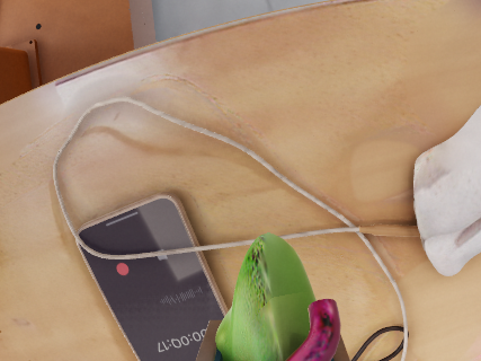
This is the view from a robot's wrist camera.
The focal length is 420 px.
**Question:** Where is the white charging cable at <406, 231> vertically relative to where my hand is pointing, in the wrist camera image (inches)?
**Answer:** 0.8in up

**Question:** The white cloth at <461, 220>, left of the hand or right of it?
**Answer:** Right

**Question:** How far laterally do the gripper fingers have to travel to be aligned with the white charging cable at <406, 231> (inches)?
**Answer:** 3.5in to the right

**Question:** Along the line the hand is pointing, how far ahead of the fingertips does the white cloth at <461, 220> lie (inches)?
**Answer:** Around 3.8in

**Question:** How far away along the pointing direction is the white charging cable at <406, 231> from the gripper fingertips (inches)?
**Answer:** Around 4.1in

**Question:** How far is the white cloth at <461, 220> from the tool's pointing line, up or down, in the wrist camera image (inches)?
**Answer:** 1.2in up

